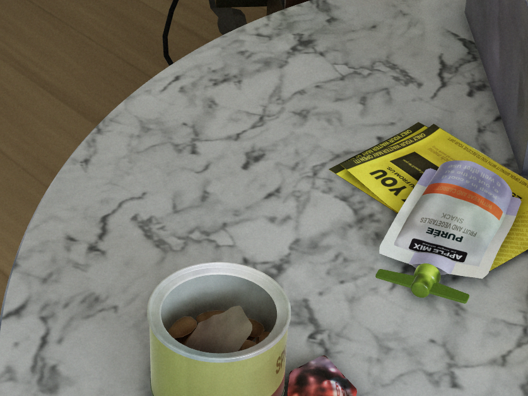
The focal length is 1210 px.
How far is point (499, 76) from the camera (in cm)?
101.5
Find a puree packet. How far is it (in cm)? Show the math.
Pixel: (443, 211)
Edge pixels: (407, 198), (501, 245)
Apparent size = sqrt((501 - 407)^2 + (245 - 198)^2) = 105 px
Real size ≈ 7.9 cm
Depth = focal length * real size / apparent size = 1210 * 7.9 / 105 = 91.0 cm
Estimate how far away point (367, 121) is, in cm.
100.2
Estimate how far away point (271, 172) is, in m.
0.940
